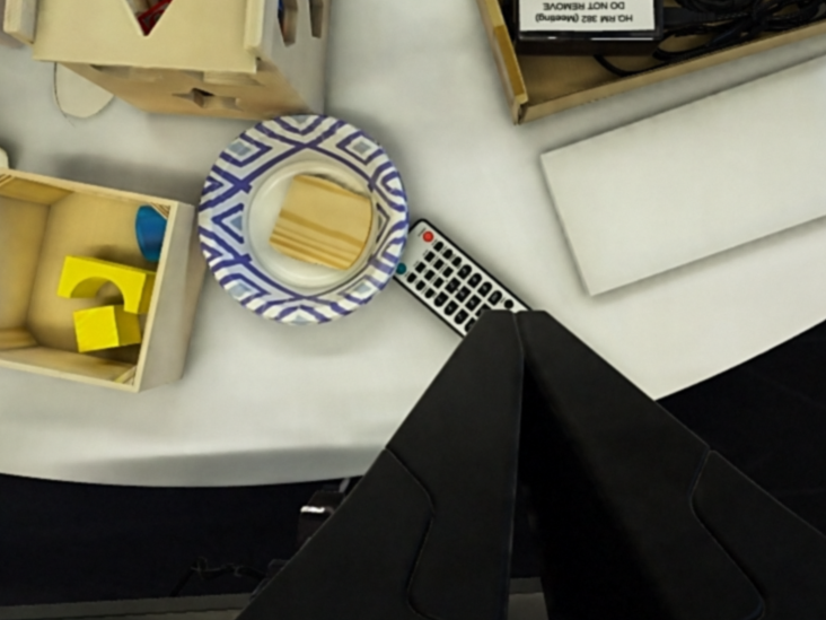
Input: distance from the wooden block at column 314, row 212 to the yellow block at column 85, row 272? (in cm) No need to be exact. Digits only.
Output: 17
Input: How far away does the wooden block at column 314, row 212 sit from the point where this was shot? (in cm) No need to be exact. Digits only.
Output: 45
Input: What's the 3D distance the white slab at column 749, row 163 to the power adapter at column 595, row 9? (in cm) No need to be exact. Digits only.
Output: 16
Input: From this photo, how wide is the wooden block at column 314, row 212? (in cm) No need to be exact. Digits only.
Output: 7
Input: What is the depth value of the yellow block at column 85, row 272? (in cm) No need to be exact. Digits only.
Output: 42
